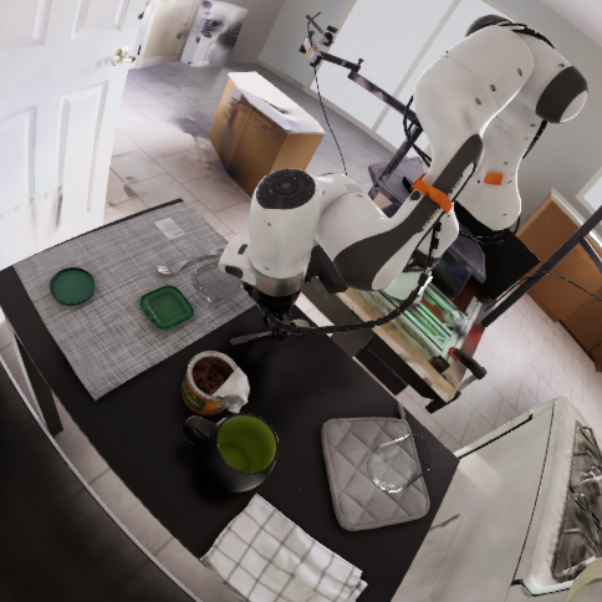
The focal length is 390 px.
- range to the clear stemless glass at x=411, y=453 (cm): 62.4
- the grey woven placemat at x=120, y=263 camera depth (cm): 70.2
- more distant: point x=479, y=447 or the white checked towel at x=265, y=577: point x=479, y=447
- camera depth of the opened orange can at x=226, y=396 (cm): 54.4
